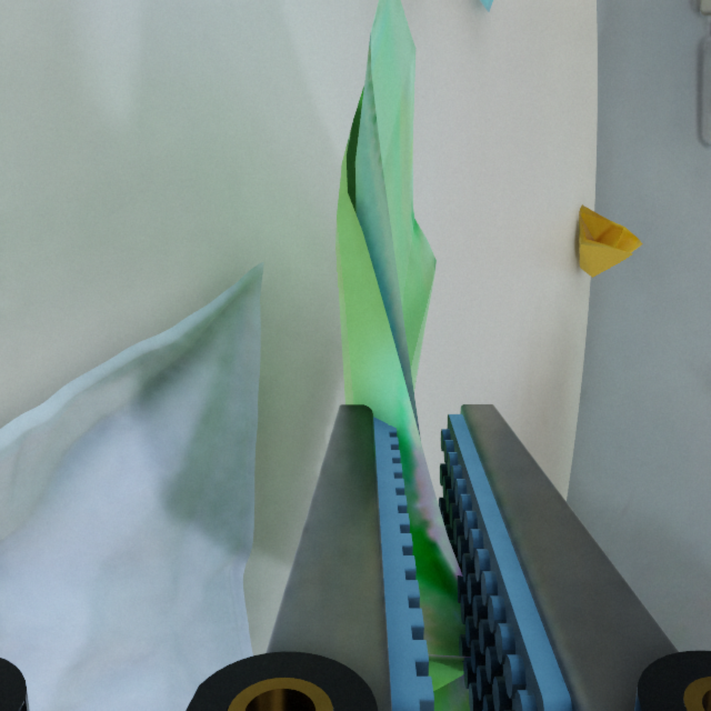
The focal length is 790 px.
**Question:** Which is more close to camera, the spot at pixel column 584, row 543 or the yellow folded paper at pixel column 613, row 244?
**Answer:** The spot at pixel column 584, row 543 is nearer.

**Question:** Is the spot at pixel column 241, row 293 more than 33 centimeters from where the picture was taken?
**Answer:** No.

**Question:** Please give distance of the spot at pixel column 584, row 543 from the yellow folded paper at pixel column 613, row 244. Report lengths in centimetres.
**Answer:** Straight line: 67.2 centimeters.

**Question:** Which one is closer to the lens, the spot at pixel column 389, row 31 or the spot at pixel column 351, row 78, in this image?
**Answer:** I'd say the spot at pixel column 389, row 31.

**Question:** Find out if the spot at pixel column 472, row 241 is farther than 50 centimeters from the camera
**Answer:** No.

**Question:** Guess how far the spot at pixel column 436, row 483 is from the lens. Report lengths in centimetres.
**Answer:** The spot at pixel column 436, row 483 sits about 37.6 centimeters away.

